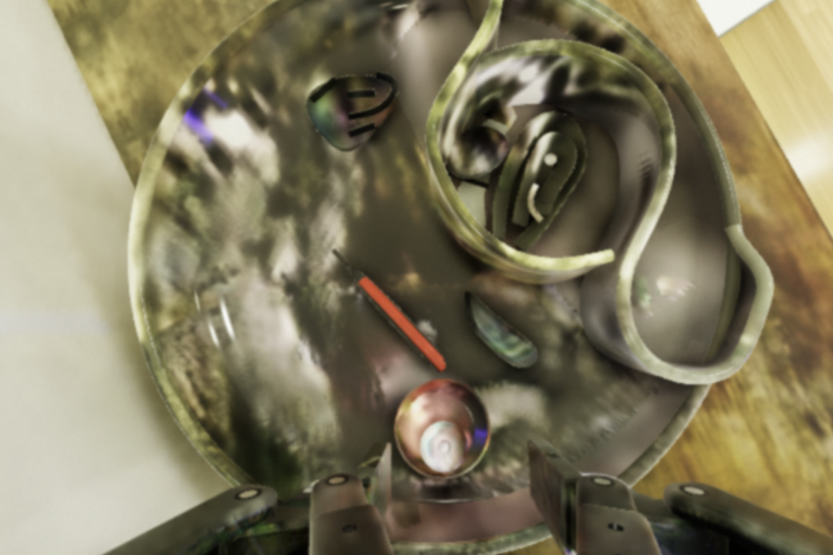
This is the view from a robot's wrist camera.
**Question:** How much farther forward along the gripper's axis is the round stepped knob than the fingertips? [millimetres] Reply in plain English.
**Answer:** The forward distance from the fingertips along the tool axis to the round stepped knob is 28 millimetres.

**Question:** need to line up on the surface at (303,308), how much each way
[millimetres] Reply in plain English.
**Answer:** Getting the TCP in line with the surface at (303,308) takes 84 millimetres left and 65 millimetres up.

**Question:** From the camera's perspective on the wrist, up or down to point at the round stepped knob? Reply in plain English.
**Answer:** To point straight at the round stepped knob, the robot's hand shifts in its camera picture up.

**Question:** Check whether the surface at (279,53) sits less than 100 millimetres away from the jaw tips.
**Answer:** no

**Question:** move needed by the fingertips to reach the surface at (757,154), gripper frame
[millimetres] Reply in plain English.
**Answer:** To touch the surface at (757,154), the robot must shift its gripper 171 millimetres right, 153 millimetres up and 53 millimetres forward.

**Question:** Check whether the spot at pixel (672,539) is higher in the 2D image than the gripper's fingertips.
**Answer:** No.

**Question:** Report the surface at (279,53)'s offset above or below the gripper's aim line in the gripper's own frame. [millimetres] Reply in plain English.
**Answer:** In the tool frame, the vertical correction needed to align with the surface at (279,53) is 192 millimetres up.

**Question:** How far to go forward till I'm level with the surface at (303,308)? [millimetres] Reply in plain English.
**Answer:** The gripper's remaining advance to be level with the surface at (303,308) is 52 millimetres.

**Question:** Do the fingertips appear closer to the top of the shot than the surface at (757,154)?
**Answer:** No.

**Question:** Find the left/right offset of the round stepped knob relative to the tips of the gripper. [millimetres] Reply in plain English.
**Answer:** To be in line with the round stepped knob, the fingertips should slide 11 millimetres left.

